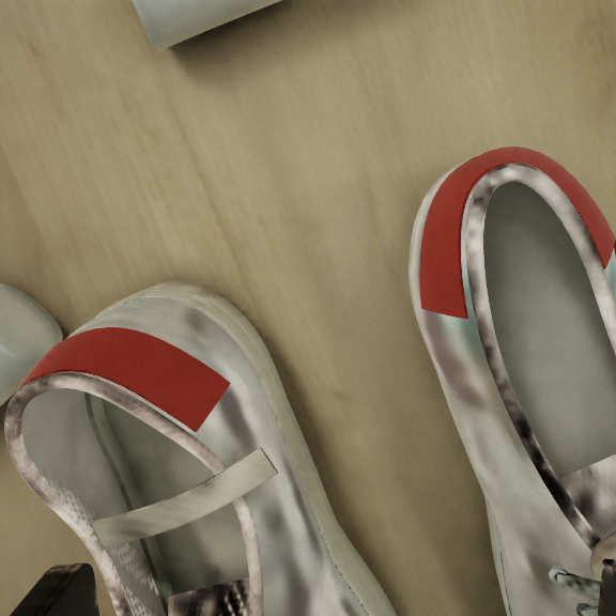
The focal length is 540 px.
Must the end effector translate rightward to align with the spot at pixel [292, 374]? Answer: No.
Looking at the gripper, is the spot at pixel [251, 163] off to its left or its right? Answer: Left.
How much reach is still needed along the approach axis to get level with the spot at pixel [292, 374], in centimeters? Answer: Approximately 10.0 centimeters.
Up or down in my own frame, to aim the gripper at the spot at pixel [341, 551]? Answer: Down.
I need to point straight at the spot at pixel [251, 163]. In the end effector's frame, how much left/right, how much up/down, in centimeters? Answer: Left 3.3 centimeters; up 8.4 centimeters.
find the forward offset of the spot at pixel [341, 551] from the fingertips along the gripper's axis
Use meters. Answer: Approximately 0.084 meters.
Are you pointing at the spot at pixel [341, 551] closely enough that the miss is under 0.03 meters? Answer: No.
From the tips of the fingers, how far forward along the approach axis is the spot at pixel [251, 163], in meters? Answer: Approximately 0.100 meters.
